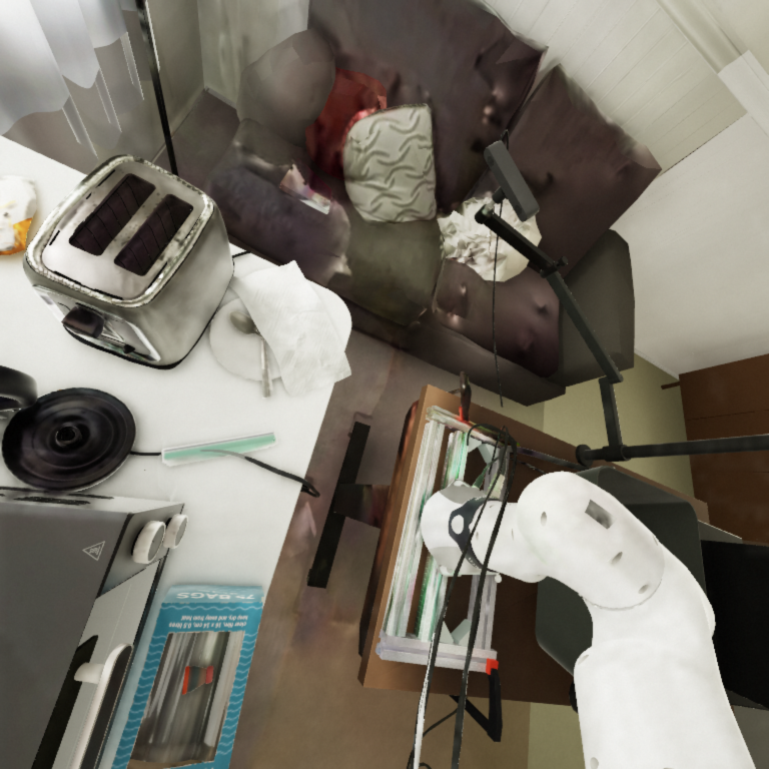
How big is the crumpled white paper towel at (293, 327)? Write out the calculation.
Real size ≈ 27.0 cm
Edges: (262, 270), (325, 385)
Size in pixels = √((325 − 262)² + (385 − 270)²) = 131 px
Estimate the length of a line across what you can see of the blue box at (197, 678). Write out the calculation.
Real size ≈ 12.8 cm
Edges: (142, 667), (245, 689)
Size in pixels = √((245 − 142)² + (689 − 667)²) = 105 px
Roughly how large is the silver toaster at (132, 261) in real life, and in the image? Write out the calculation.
Real size ≈ 28.3 cm
Edges: (83, 343), (183, 180)
Size in pixels = √((183 − 83)² + (343 − 180)²) = 191 px
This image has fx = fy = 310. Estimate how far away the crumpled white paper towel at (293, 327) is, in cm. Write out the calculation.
Depth = focal length × real size / size in pixels = 310 × 27.0 / 131 = 63.9 cm
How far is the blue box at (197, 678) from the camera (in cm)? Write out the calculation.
Depth = focal length × real size / size in pixels = 310 × 12.8 / 105 = 37.8 cm
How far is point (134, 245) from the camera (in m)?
0.41
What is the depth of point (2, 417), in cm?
43.1
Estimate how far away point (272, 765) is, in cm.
102.5
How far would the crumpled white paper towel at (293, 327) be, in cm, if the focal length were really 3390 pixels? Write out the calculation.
Depth = focal length × real size / size in pixels = 3390 × 27.0 / 131 = 698.7 cm
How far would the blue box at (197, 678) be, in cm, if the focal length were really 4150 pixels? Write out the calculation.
Depth = focal length × real size / size in pixels = 4150 × 12.8 / 105 = 505.9 cm
